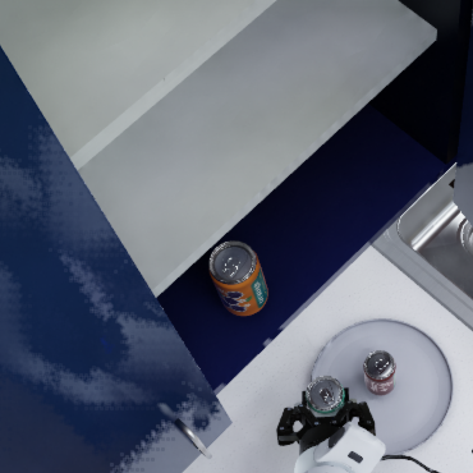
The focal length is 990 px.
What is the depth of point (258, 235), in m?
1.239
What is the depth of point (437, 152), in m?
1.260
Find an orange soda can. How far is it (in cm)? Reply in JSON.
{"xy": [233, 269], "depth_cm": 110.9}
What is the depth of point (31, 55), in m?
0.741
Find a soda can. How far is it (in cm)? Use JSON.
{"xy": [379, 368], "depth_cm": 173.5}
